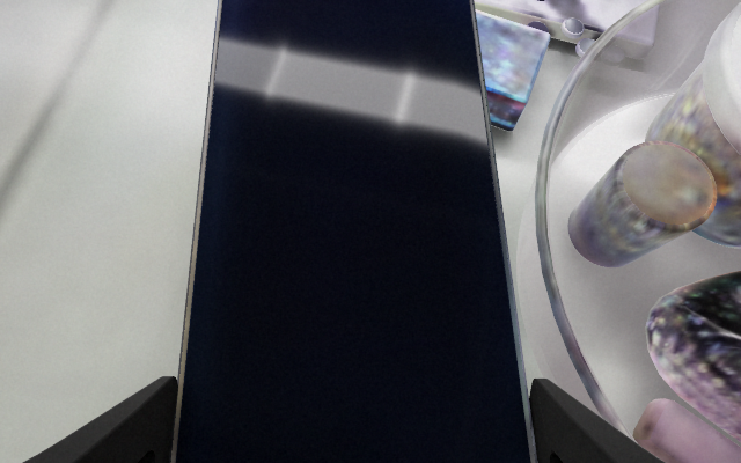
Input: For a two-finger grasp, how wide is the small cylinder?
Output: The small cylinder: about 0.031 m.
